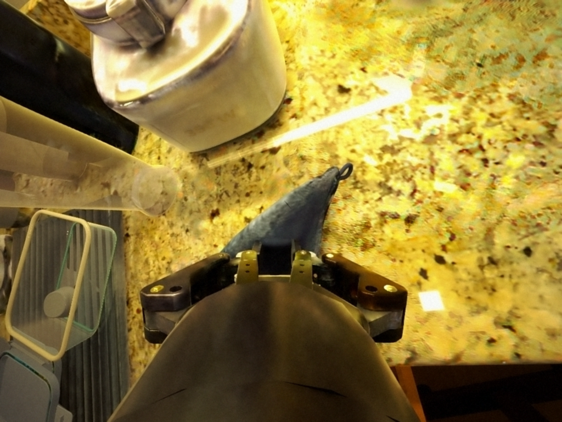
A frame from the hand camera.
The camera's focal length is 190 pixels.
Along the camera's viewing axis, pixel x=512, y=318 is 7 inches out.
The depth gap between pixel x=108, y=104 and the farther clear glass food container at x=34, y=284 is 5 inches.
The camera is separated from pixel x=142, y=88 by 7 inches.
From the camera's viewpoint, the closer of pixel x=350, y=359 and pixel x=172, y=85 is pixel x=350, y=359.
The scene depth at pixel x=315, y=317 is 2 inches.
